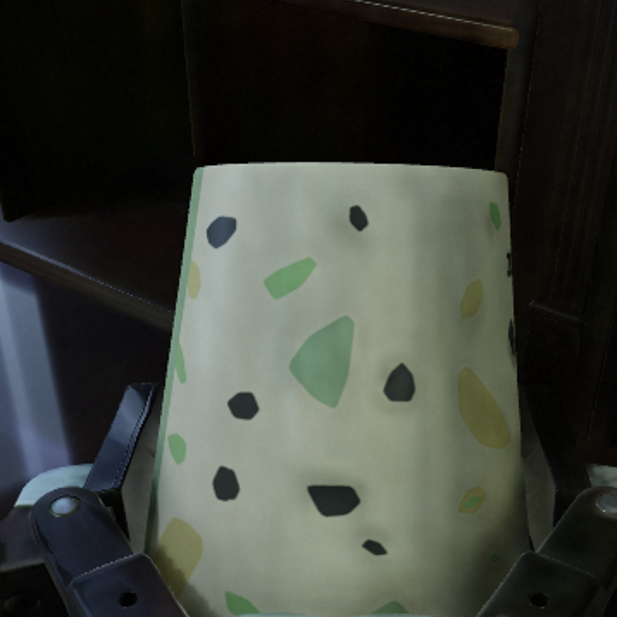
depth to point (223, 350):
149 millimetres
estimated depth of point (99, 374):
330 millimetres
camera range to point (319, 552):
140 millimetres
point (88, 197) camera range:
445 millimetres
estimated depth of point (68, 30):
414 millimetres
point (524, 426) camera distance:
179 millimetres
